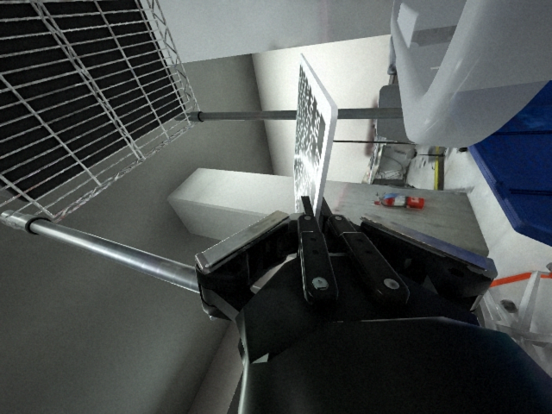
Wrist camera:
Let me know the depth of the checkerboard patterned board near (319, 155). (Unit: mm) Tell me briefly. About 121 mm.
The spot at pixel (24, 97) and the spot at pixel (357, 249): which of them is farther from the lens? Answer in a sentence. It's the spot at pixel (24, 97).
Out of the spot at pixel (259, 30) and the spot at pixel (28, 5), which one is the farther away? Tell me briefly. the spot at pixel (259, 30)
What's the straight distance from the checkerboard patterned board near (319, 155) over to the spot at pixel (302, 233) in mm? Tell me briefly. Straight line: 49 mm.
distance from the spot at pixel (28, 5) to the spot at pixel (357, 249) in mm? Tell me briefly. roughly 630 mm
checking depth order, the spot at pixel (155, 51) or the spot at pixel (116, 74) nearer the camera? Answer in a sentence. The spot at pixel (116, 74) is in front.
